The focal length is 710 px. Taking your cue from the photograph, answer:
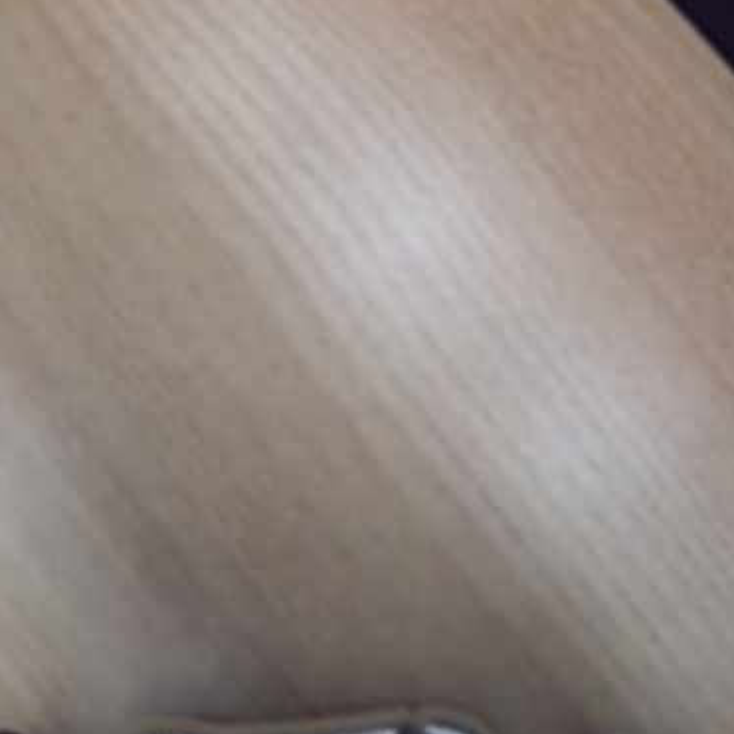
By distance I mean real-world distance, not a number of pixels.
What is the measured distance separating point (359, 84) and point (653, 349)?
0.047 meters

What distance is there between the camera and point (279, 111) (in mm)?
80

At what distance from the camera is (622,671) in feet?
0.254

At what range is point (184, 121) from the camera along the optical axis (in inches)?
3.14

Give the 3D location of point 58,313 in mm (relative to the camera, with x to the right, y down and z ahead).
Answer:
(-36, -6, 79)

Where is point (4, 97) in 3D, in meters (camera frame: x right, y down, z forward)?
(-0.047, -0.034, 0.080)

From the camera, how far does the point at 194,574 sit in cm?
7.7

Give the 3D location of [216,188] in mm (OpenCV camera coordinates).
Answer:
(-17, -21, 79)

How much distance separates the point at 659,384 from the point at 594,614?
2.8cm

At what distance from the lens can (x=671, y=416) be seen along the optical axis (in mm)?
79

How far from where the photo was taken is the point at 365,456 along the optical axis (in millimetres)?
78

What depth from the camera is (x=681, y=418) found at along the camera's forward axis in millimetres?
79

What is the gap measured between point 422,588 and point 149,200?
0.055 metres

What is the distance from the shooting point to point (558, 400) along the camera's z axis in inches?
3.10

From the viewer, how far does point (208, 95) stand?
80 millimetres

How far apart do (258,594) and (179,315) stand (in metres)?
0.033
